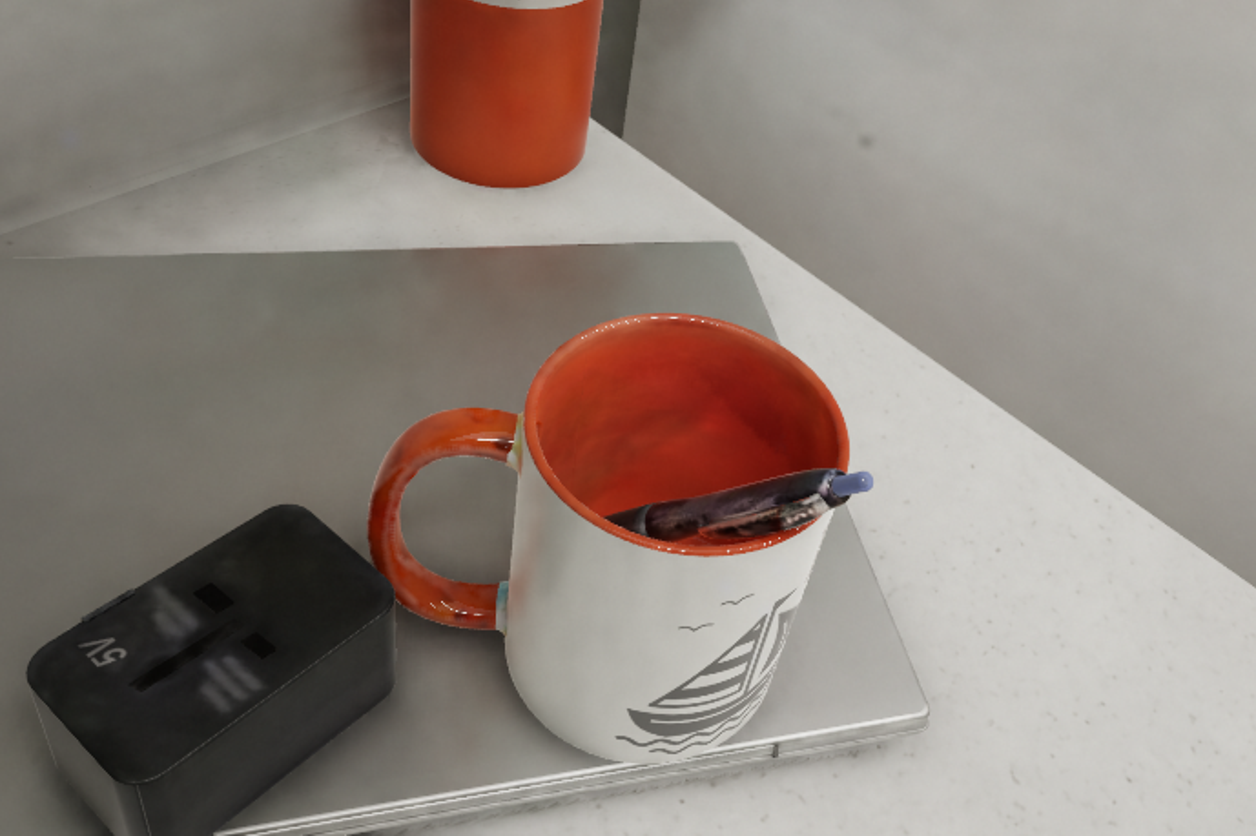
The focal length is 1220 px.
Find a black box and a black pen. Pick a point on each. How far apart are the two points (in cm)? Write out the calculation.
Black box: at (256, 647), depth ~ 29.7 cm
Black pen: at (746, 503), depth ~ 29.4 cm
Gap in the image plane ~ 12.5 cm
Depth gap = 29.7 - 29.4 = 0.3 cm
Straight-line distance = sqrt(gap in the image plane**2 + depth gap**2) = sqrt(12.5**2 + 0.3**2) = 12.5 cm
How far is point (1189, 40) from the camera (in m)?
0.464
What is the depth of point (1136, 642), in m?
0.432
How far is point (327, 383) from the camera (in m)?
0.419
